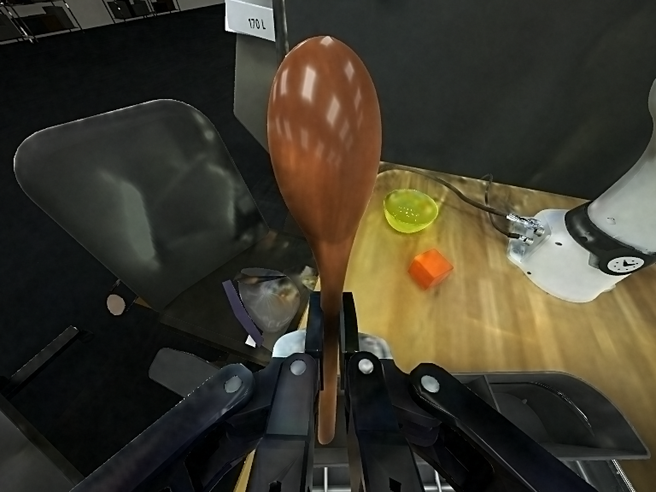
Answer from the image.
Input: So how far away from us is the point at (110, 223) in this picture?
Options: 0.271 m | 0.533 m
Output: 0.533 m
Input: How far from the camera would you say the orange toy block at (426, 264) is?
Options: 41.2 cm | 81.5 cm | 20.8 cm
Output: 41.2 cm
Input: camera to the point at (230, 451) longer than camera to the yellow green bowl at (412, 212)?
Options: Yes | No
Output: No
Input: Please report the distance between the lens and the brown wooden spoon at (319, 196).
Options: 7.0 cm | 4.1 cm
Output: 7.0 cm
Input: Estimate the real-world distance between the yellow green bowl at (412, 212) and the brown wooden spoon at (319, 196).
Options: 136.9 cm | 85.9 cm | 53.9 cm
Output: 53.9 cm
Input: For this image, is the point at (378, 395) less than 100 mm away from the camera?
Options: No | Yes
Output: Yes
